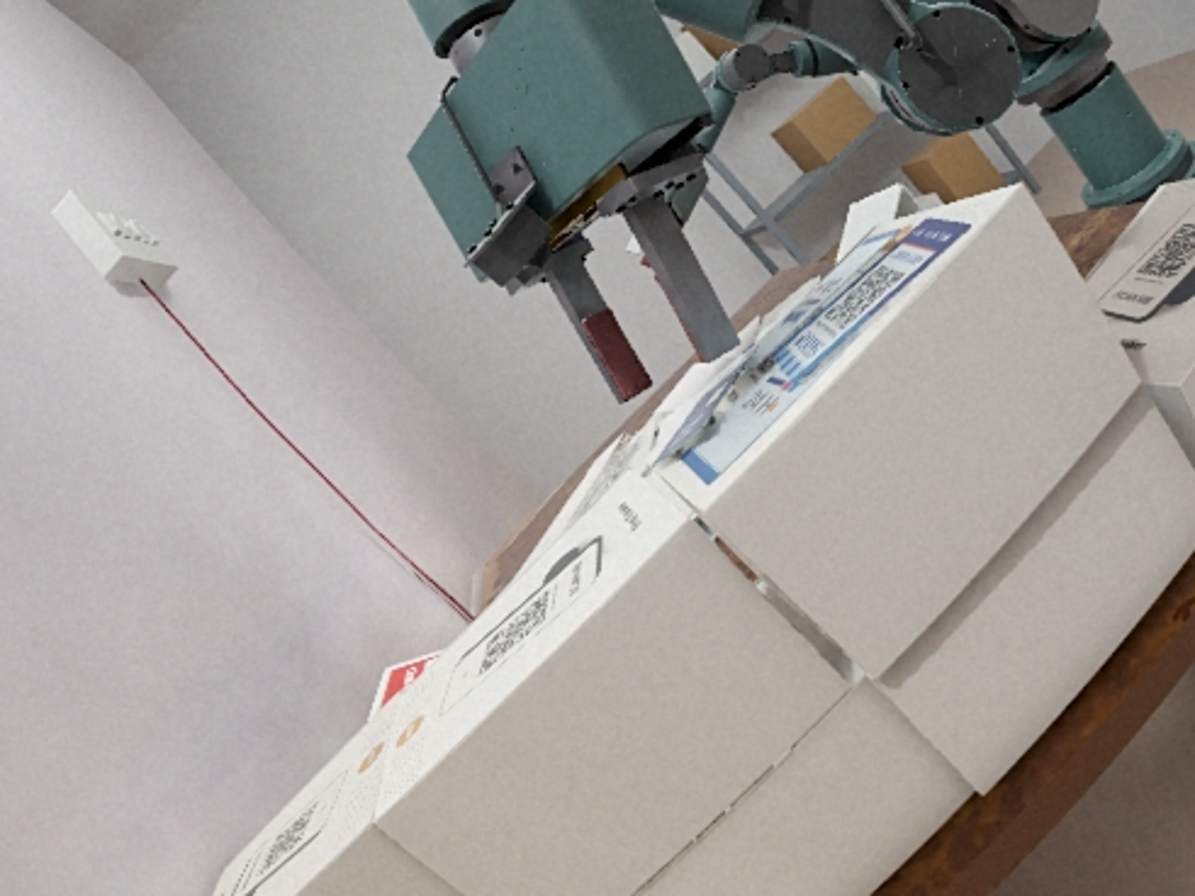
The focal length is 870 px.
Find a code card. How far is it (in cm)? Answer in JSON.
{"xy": [789, 359], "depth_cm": 33.1}
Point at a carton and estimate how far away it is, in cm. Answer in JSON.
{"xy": [1025, 614], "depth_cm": 31.7}
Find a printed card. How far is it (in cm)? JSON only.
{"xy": [704, 451], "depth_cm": 32.8}
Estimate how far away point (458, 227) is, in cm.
38.5
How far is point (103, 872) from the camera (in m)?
0.305
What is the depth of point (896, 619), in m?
0.298
